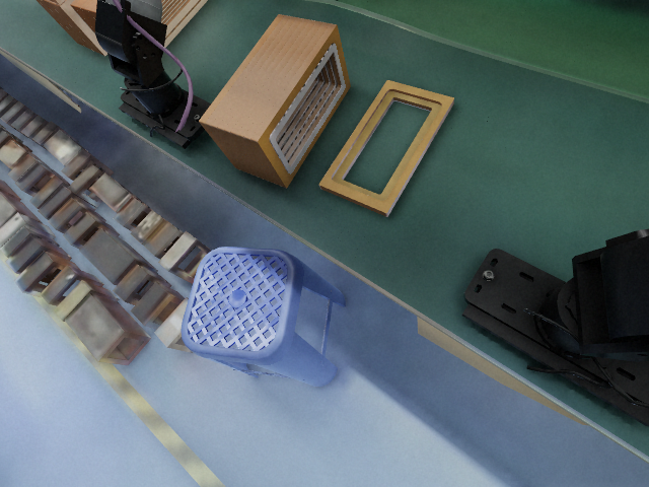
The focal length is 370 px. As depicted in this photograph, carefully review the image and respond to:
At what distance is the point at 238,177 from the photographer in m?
0.566

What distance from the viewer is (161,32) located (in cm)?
53.6

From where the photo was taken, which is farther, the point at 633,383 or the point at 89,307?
the point at 89,307

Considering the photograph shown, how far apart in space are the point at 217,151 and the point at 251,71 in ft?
0.503

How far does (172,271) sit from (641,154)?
1247mm

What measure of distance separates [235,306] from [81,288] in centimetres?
82.6

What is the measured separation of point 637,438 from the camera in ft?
1.086

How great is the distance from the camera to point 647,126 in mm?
444

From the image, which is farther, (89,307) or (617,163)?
(89,307)

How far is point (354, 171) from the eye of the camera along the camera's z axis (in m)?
0.520

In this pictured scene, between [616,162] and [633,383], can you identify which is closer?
[633,383]

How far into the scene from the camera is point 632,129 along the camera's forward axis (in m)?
0.447

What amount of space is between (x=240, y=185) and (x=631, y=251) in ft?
1.540

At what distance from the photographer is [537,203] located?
0.439 m

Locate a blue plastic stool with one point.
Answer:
[255,312]

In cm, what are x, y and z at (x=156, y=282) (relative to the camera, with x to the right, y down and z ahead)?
(-57.5, 13.4, 127.6)

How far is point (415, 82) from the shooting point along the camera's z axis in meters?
0.557

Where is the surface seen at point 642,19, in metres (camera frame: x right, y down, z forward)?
(0.454, -0.319, 0.509)
